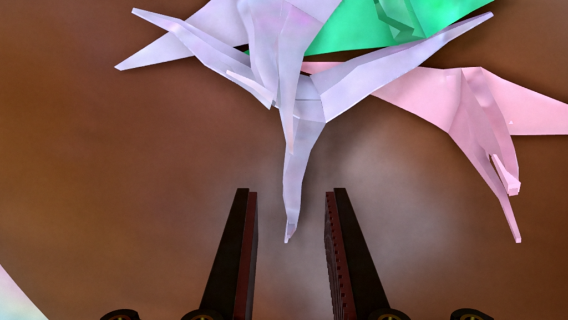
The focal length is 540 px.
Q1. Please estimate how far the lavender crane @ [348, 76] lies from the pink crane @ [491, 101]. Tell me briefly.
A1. Somewhere around 4.9 cm.

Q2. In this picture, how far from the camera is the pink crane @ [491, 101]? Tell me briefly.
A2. The depth is 17.8 cm.

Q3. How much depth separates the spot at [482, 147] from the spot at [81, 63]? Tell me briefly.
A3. By about 4.2 cm.

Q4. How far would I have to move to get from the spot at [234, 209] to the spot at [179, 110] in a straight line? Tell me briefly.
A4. About 5.8 cm.

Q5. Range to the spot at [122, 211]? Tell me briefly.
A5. The spot at [122, 211] sits about 24.6 cm away.

